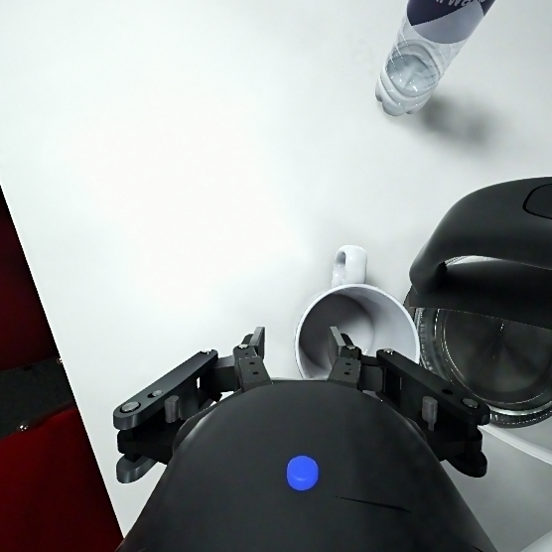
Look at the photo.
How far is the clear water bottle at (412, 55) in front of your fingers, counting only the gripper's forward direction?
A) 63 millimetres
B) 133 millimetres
A) 63 millimetres
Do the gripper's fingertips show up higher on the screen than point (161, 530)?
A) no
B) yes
B) yes
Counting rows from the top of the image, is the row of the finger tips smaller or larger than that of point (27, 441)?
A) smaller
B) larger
A) smaller
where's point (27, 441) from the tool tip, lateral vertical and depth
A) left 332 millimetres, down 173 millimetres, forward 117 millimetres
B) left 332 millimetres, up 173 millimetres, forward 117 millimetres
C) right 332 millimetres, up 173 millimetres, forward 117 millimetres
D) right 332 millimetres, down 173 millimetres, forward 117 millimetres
A) left 332 millimetres, down 173 millimetres, forward 117 millimetres
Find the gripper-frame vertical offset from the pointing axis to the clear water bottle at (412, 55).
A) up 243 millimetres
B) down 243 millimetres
A) up 243 millimetres
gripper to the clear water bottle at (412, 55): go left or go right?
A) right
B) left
A) right
